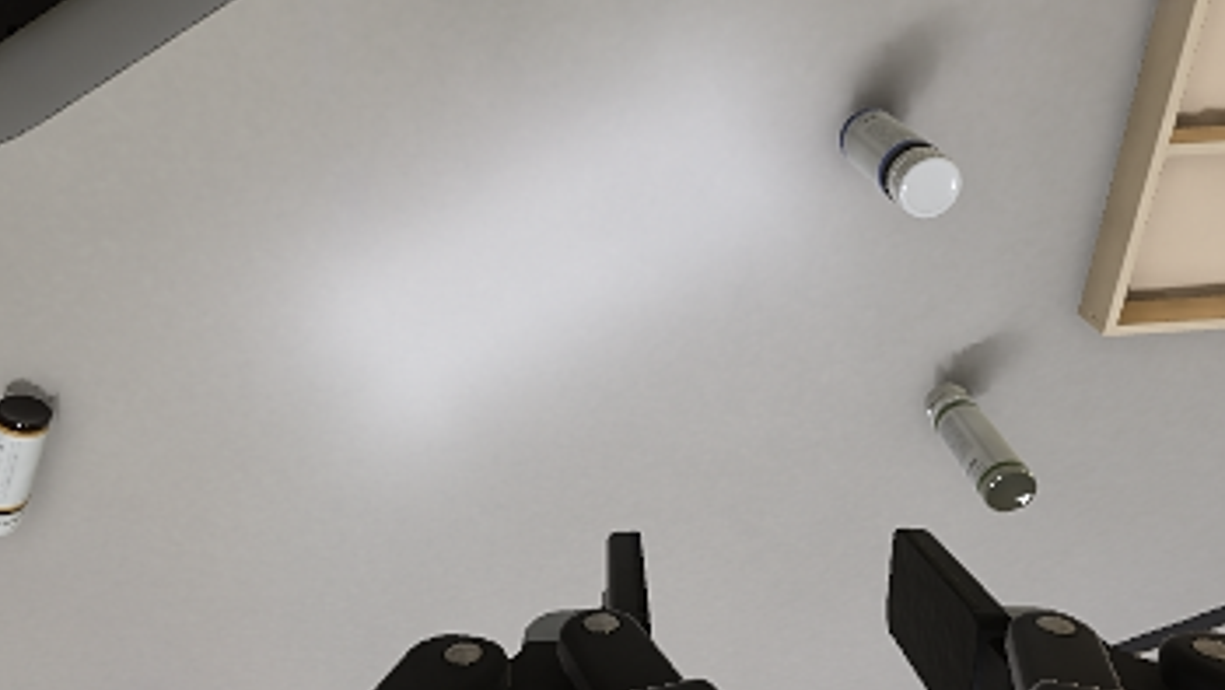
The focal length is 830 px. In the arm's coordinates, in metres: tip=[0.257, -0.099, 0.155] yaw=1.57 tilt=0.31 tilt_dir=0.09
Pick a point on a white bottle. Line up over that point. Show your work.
White bottle: at (12, 450)
Where the gripper would land: (658, 194)
Error right in the picture ≈ -0.312 m
Error up in the picture ≈ -0.118 m
Picture right, in the arm's axes = (cos(yaw), sin(yaw)) = (cos(1.57), sin(1.57)) = (0.001, 1.000)
Picture up, in the arm's axes = (-sin(yaw), cos(yaw)) = (-1.000, 0.001)
Move = error right * picture right + error up * picture up = -0.312 * (0.001, 1.000) + (-0.118) * (-1.000, 0.001) = (0.118, -0.312) m
Goal = tip + move = (0.257, -0.099) + (0.118, -0.312) = (0.375, -0.411) m
Distance to move = sqrt(0.118^2 + (-0.312)^2) = 0.334 m
Already lined up (within 0.02 m)? 0.334 >= 0.02, so no
